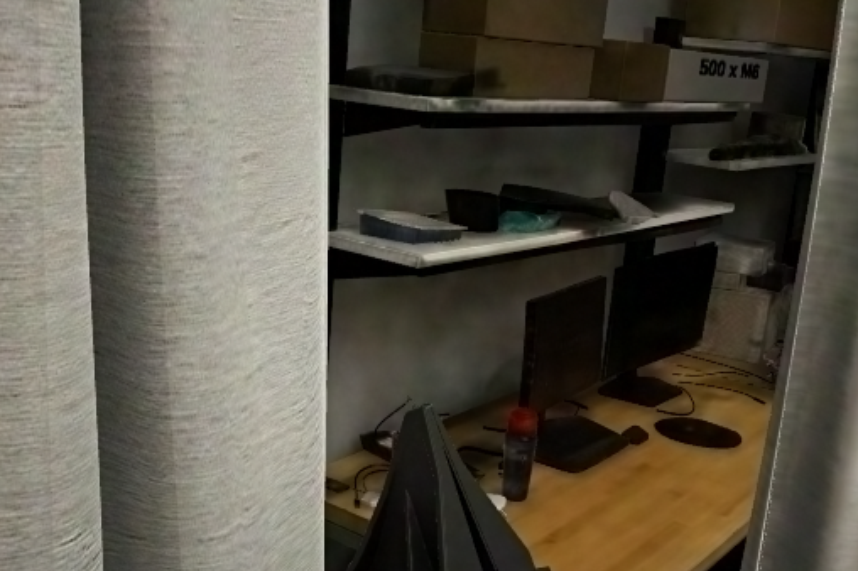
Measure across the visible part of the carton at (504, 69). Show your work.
Actual size ≈ 13.2 cm
Edges: (502, 97), (507, 38)
Apparent size = √((507 - 502)² + (97 - 38)²) = 59 px
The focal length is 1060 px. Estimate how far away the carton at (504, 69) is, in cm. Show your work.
Depth = focal length · actual size / apparent size = 1060 · 13.2 / 59 = 237.2 cm
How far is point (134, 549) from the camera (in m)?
0.67
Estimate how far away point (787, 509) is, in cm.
177.0
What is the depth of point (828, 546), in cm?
168.0
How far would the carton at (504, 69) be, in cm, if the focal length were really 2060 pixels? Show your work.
Depth = focal length · actual size / apparent size = 2060 · 13.2 / 59 = 460.9 cm
